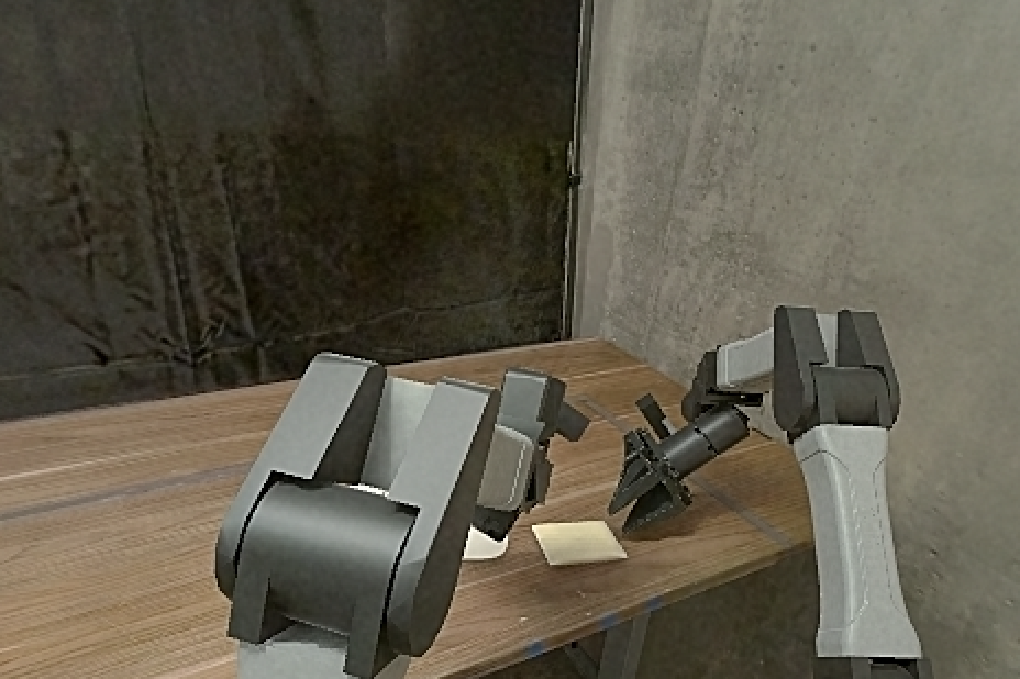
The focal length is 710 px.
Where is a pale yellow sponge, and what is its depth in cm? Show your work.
Position in the image: (561, 537)
Endpoints: (541, 545), (617, 540)
Apparent size = sqrt((617 - 541)^2 + (545 - 540)^2) = 76 px
Real size ≈ 10.1 cm
Depth = focal length * real size / apparent size = 710 * 10.1 / 76 = 94.4 cm
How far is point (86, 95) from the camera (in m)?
0.959
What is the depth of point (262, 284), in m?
1.190
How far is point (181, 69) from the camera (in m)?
1.001
